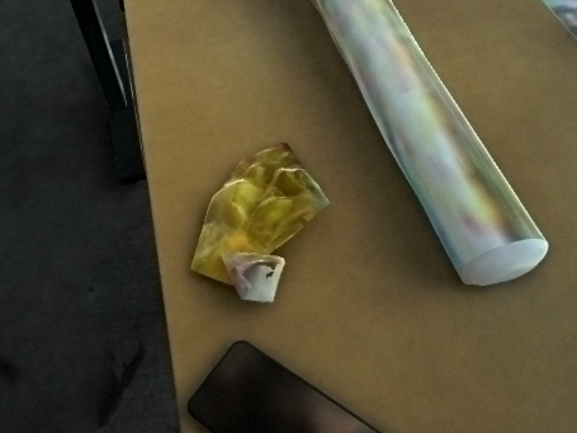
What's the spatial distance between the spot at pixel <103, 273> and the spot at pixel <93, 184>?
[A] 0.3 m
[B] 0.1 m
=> [A]
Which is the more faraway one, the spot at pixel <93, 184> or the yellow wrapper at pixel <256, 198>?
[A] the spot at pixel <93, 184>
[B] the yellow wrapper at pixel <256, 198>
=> [A]
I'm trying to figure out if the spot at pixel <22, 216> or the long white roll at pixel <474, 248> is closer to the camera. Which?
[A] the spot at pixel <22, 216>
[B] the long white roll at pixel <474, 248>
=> [B]
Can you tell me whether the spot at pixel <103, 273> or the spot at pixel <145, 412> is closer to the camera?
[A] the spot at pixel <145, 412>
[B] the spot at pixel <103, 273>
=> [A]
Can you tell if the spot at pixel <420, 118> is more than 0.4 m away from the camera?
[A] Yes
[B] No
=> [A]
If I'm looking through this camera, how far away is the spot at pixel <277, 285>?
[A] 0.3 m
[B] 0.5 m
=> [B]
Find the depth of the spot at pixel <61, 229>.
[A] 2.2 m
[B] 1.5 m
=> [B]
